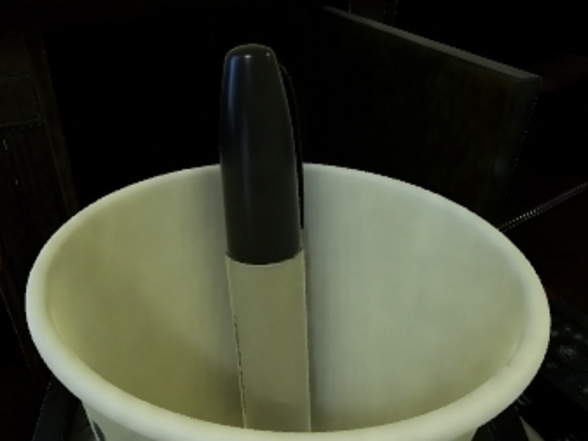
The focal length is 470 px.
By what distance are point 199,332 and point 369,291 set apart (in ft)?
0.162

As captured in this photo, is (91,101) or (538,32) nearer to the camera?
(91,101)

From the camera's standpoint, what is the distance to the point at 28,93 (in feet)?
0.607

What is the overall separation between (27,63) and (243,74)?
0.439ft

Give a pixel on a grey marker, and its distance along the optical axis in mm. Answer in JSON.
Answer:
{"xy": [280, 314], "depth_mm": 118}

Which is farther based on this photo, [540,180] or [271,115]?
[540,180]

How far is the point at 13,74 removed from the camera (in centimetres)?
18.1

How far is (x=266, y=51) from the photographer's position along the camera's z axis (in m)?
0.101

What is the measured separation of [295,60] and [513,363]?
0.926 feet

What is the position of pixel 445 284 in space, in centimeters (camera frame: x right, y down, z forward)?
(3.3, 1.4, 10.9)

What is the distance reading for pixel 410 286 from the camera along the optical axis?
0.119 m

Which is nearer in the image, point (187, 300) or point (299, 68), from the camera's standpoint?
point (187, 300)

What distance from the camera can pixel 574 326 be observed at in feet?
1.016

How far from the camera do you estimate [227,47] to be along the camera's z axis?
0.378m

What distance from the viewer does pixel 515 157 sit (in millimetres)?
162

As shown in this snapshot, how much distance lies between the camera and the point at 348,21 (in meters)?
0.231

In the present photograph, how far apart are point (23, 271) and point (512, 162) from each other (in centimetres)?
22.0

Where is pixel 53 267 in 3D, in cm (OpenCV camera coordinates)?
(-4.3, 0.8, 7.9)
